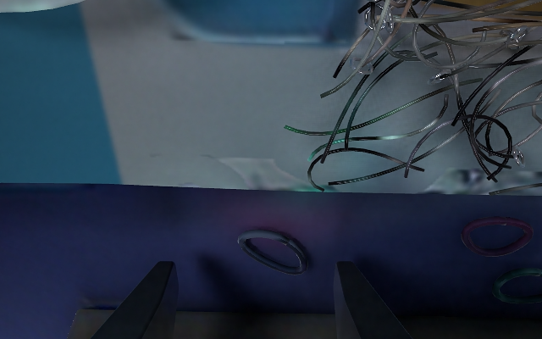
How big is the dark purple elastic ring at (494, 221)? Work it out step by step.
Real span ≈ 1.8 cm
Edges: (460, 236), (532, 236)
Span in pixels = 532 - 460 = 72 px
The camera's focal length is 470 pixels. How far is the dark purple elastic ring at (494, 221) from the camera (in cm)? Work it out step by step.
Depth = focal length * real span / span in pixels = 470 * 1.8 / 72 = 11.8 cm
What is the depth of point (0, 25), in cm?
8.7
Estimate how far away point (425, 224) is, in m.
0.121
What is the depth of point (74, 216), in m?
0.123
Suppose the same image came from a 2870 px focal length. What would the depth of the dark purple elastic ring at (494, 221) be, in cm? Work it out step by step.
Depth = focal length * real span / span in pixels = 2870 * 1.8 / 72 = 71.8 cm
